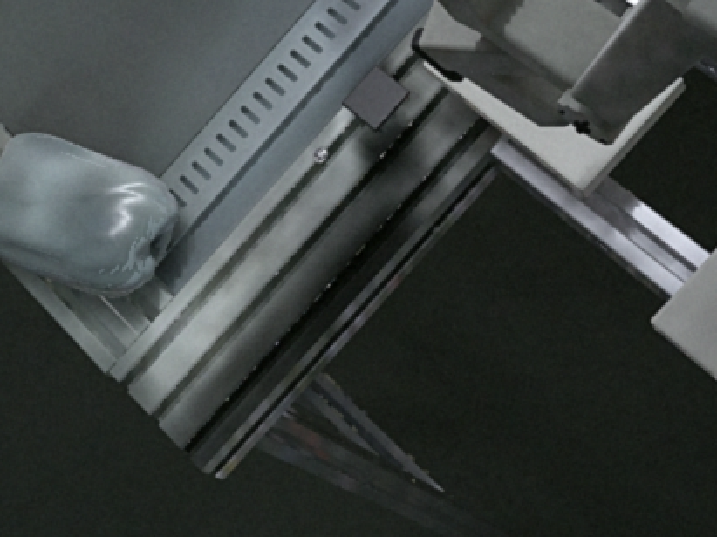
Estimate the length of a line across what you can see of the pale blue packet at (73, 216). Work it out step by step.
Actual size ≈ 7.9 cm
Endpoints: (50, 279), (97, 153)
Apparent size = √((97 - 50)² + (279 - 153)²) = 134 px
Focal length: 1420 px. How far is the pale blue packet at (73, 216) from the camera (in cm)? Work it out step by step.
Depth = focal length · actual size / apparent size = 1420 · 7.9 / 134 = 83.7 cm
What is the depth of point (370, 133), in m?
0.81
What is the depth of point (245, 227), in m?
0.83
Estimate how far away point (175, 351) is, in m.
0.82
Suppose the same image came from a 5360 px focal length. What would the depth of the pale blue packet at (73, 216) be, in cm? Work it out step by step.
Depth = focal length · actual size / apparent size = 5360 · 7.9 / 134 = 316.0 cm
